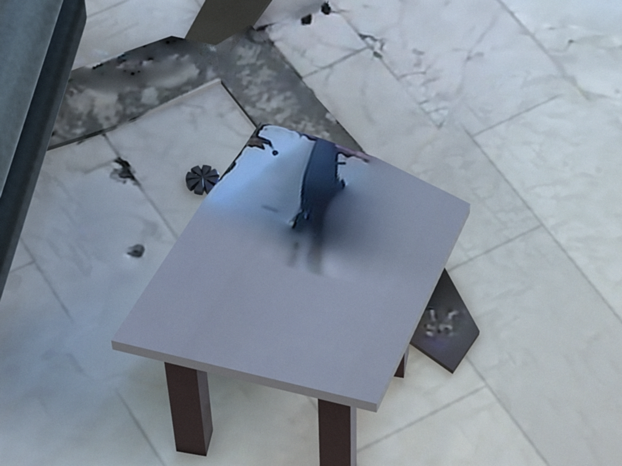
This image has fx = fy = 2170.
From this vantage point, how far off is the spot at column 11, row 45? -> About 2.03 m.
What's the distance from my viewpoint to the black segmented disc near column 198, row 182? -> I'd estimate 2.16 m.
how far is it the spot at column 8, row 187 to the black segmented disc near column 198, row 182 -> Roughly 0.21 m.
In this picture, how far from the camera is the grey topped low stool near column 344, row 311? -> Approximately 1.81 m.
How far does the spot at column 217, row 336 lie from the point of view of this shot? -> Depth: 1.79 m.
